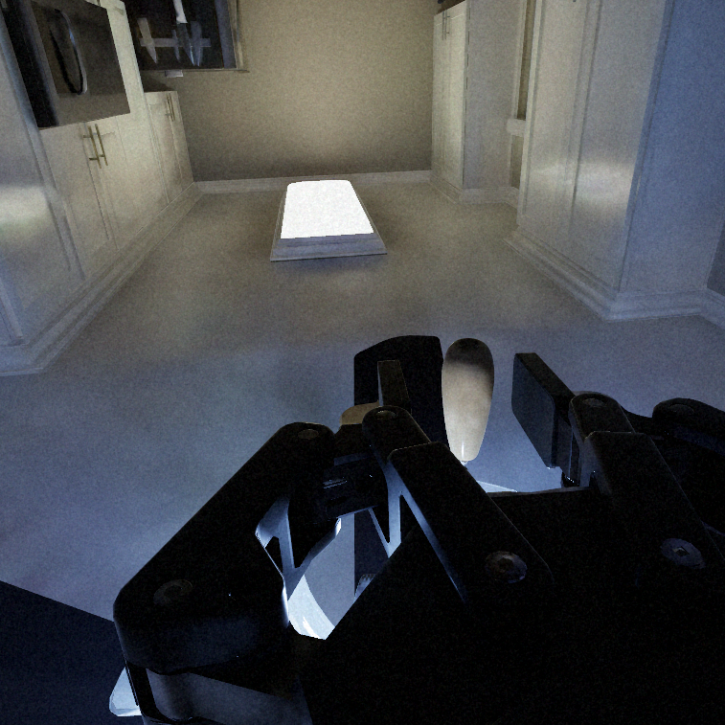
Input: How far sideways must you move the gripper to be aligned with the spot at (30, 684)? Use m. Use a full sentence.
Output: Relative to the jaws, the side-to-side position of the spot at (30, 684) is 0.290 m to the left.
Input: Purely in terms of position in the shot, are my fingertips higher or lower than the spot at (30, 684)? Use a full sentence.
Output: The fingertips are higher in the shot.
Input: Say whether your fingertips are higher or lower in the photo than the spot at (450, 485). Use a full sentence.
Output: In the photo, the fingertips appear higher than the spot at (450, 485).
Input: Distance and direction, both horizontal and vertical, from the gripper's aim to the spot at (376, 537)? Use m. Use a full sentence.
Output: For the TCP to aim directly at the spot at (376, 537), the required in-plane correction is 0.014 m to the left and 0.301 m down.
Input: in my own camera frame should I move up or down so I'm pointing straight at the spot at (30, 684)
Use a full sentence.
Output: Per the wrist feed, pointing the jaws at the spot at (30, 684) needs a move down.
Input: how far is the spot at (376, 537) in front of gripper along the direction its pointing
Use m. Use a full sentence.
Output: The approach depth from the fingertips to the spot at (376, 537) is about 0.279 m.
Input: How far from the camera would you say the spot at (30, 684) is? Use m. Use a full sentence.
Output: The distance from the camera to the spot at (30, 684) is 0.397 m.
